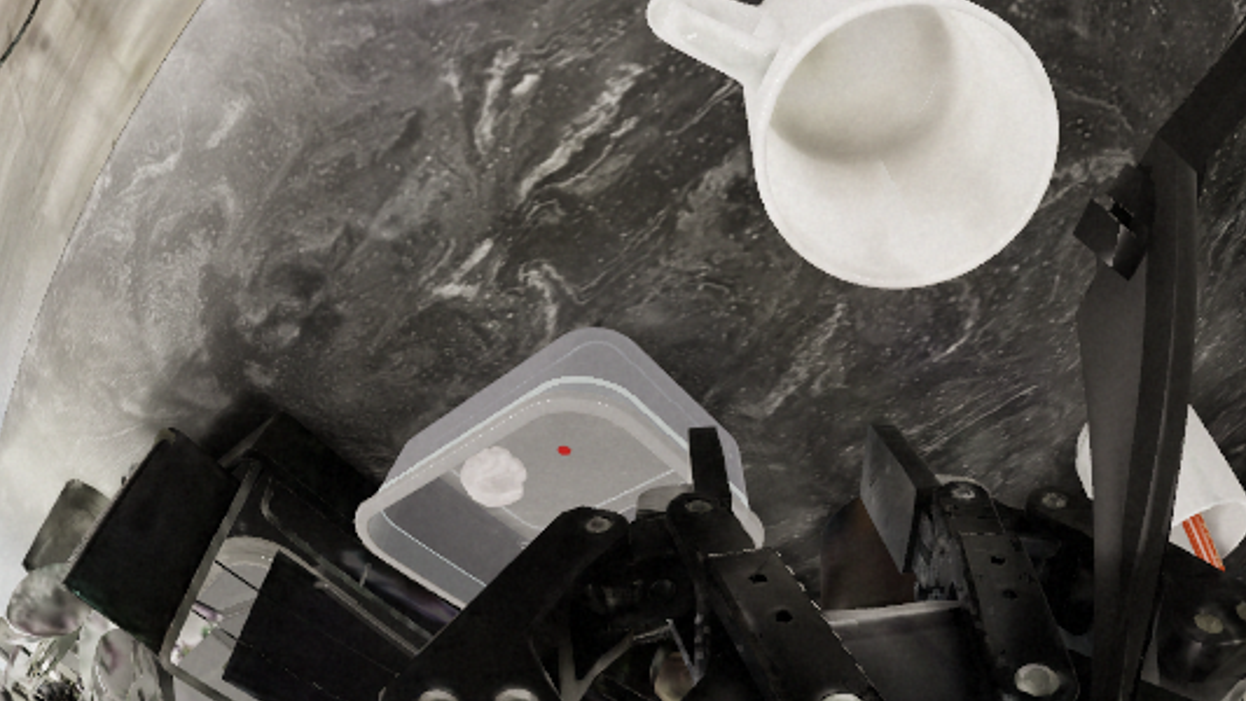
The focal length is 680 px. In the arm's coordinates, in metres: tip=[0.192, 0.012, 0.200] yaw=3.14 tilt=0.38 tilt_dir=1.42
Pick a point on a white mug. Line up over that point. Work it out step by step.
White mug: pixel (887, 190)
Where the gripper would land: (760, 224)
Error right in the picture ≈ 0.037 m
Error up in the picture ≈ 0.036 m
Picture right, in the arm's axes = (cos(yaw), sin(yaw)) = (cos(3.14), sin(3.14)) = (-1.000, 0.002)
Picture up, in the arm's axes = (-sin(yaw), cos(yaw)) = (-0.002, -1.000)
Move = error right × picture right + error up × picture up = 0.037 × (-1.000, 0.002) + 0.036 × (-0.002, -1.000) = (-0.037, -0.036) m
Goal = tip + move = (0.192, 0.012) + (-0.037, -0.036) = (0.155, -0.024) m
Distance to move = √((-0.037)² + (-0.036)²) = 0.052 m
Lined up already (within 0.02 m)? 0.052 ≥ 0.02, so no
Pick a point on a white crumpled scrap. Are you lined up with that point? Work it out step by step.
White crumpled scrap: pixel (482, 480)
Where the gripper would land: (760, 224)
Error right in the picture ≈ -0.132 m
Error up in the picture ≈ -0.142 m
Picture right, in the arm's axes = (cos(yaw), sin(yaw)) = (cos(3.14), sin(3.14)) = (-1.000, 0.002)
Picture up, in the arm's axes = (-sin(yaw), cos(yaw)) = (-0.002, -1.000)
Move = error right × picture right + error up × picture up = -0.132 × (-1.000, 0.002) + (-0.142) × (-0.002, -1.000) = (0.132, 0.142) m
Goal = tip + move = (0.192, 0.012) + (0.132, 0.142) = (0.324, 0.154) m
Distance to move = √(0.132² + 0.142²) = 0.194 m
Lined up (within 0.02 m)? 0.194 ≥ 0.02, so no
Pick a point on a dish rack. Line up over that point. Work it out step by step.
Dish rack: pixel (307, 643)
Where the gripper would land: (760, 224)
Error right in the picture ≈ -0.223 m
Error up in the picture ≈ -0.191 m
Picture right, in the arm's axes = (cos(yaw), sin(yaw)) = (cos(3.14), sin(3.14)) = (-1.000, 0.002)
Picture up, in the arm's axes = (-sin(yaw), cos(yaw)) = (-0.002, -1.000)
Move = error right × picture right + error up × picture up = -0.223 × (-1.000, 0.002) + (-0.191) × (-0.002, -1.000) = (0.223, 0.191) m
Goal = tip + move = (0.192, 0.012) + (0.223, 0.191) = (0.415, 0.203) m
Distance to move = √(0.223² + 0.191²) = 0.294 m
Lined up already (within 0.02 m)? 0.294 ≥ 0.02, so no
